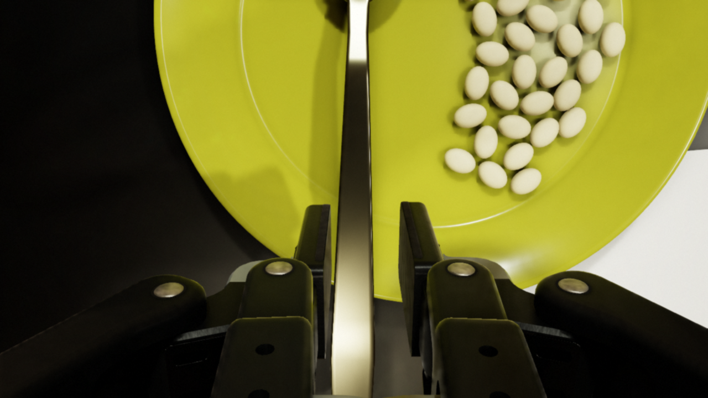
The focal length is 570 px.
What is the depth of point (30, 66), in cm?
20.8
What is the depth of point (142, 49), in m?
0.21
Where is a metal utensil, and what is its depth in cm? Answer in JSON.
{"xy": [358, 368], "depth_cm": 20.3}
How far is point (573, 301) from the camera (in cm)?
9.2
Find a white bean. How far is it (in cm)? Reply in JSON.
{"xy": [506, 95], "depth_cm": 20.2}
